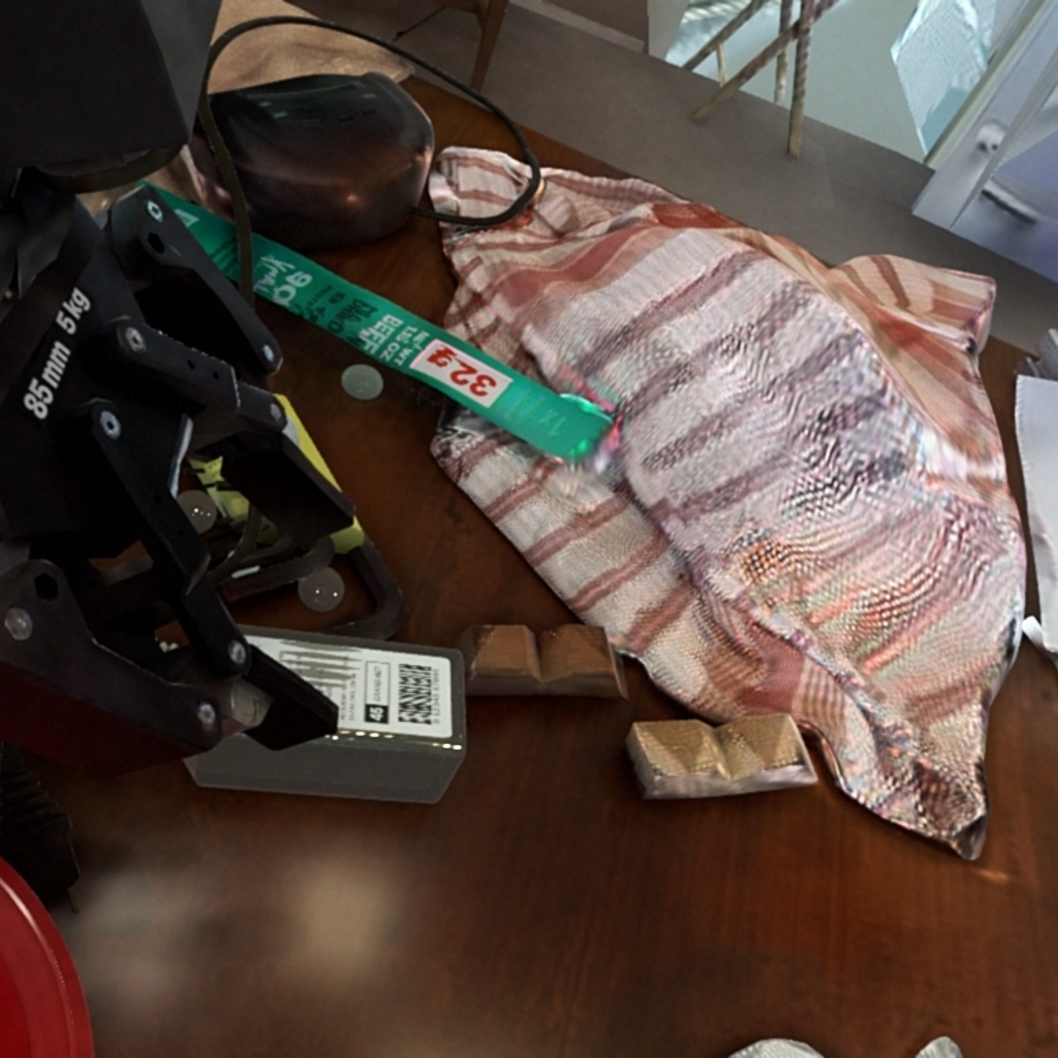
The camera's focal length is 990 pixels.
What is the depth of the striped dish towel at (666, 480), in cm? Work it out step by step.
True size ≈ 28.4 cm
Edge pixels: (440, 417), (1024, 581)
Apparent size = √((1024 - 440)² + (581 - 417)²) = 607 px
Depth = focal length × true size / apparent size = 990 × 28.4 / 607 = 46.3 cm
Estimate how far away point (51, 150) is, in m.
0.108
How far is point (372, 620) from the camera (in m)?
0.375
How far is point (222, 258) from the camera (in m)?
0.455
